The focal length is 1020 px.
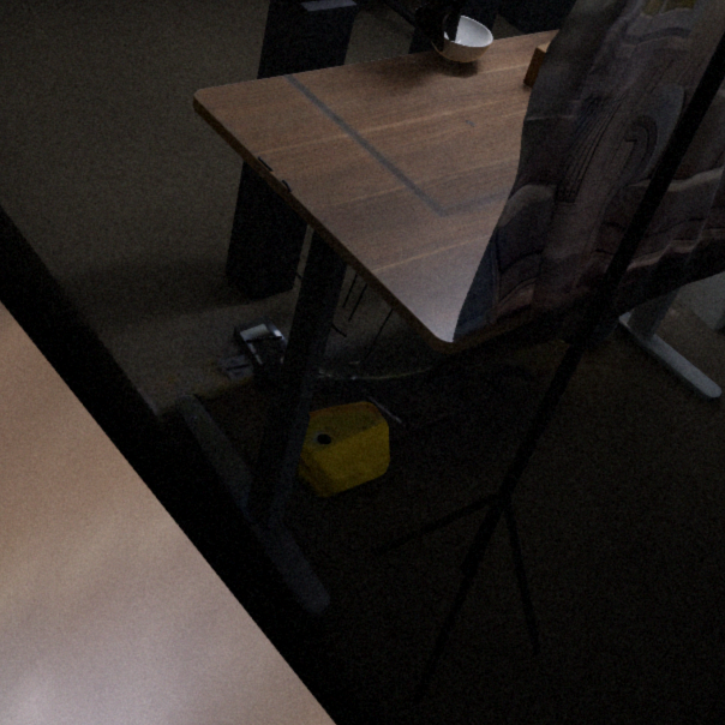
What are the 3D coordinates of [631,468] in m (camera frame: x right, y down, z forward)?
(0.719, 0.283, 2.710)

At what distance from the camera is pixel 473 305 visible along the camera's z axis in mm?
1564

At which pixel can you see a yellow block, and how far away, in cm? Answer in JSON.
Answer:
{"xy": [334, 459], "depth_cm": 240.5}

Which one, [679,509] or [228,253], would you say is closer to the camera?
[679,509]

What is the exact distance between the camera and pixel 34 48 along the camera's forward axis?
3.536 m

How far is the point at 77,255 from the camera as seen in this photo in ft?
9.287

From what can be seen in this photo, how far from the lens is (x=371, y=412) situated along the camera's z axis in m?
2.541

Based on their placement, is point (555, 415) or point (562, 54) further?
point (555, 415)

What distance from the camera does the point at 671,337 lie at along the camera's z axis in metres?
3.163

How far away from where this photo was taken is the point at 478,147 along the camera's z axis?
78.83 inches

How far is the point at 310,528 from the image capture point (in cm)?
234.0

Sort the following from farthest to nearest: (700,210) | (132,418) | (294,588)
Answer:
(132,418) → (294,588) → (700,210)

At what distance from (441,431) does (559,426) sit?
350 millimetres

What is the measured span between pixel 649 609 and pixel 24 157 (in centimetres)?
218.4

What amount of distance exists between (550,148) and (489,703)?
4.022 ft

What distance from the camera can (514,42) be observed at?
7.815 ft

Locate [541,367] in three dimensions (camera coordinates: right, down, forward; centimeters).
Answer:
(51.6, 1.6, 292.3)

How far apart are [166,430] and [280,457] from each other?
458mm
